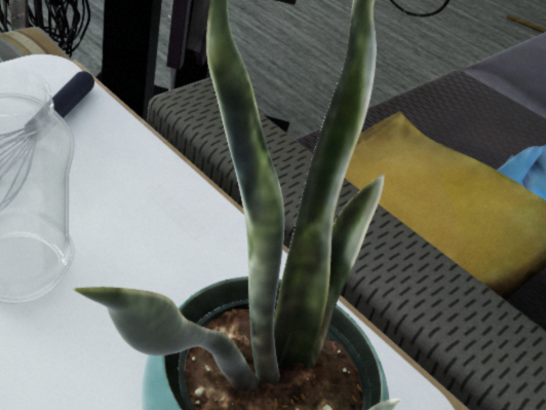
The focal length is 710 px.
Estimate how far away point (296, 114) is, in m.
1.996
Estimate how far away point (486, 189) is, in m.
0.841
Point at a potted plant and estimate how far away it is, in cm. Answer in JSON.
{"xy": [218, 384], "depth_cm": 39.3}
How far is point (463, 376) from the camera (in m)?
0.600
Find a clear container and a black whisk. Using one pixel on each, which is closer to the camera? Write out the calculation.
Clear container: pixel (25, 253), depth ≈ 50.4 cm
Black whisk: pixel (71, 94), depth ≈ 72.5 cm
Compare the depths: 50.4 < 72.5
Closer to the camera: clear container
